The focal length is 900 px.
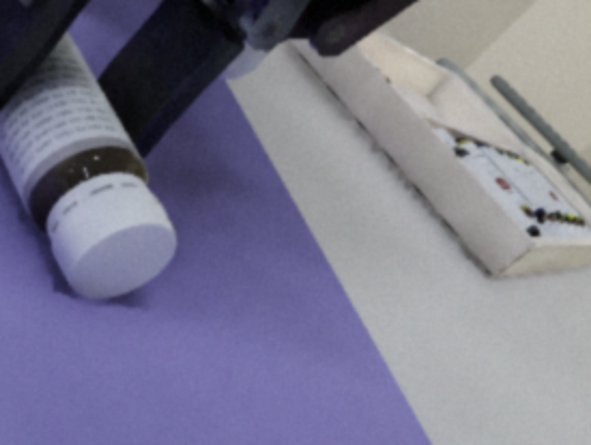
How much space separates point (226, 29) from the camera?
0.639 ft

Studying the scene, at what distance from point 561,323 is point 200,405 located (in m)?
0.34

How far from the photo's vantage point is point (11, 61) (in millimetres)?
167

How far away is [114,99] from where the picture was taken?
0.21 meters

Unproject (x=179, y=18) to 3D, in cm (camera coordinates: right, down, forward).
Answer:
(-2.6, -4.6, 20.0)

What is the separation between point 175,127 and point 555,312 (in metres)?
0.28

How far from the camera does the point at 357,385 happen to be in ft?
0.76

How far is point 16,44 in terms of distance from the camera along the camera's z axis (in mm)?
164

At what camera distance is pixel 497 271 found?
0.42 metres

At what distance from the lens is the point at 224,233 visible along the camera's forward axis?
0.786 feet

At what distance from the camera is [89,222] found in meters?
0.16

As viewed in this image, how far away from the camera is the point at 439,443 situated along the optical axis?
250 mm

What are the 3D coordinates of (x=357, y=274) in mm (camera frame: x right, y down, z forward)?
(21, 17, 300)

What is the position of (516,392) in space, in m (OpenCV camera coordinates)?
(0.081, 0.061, 0.332)
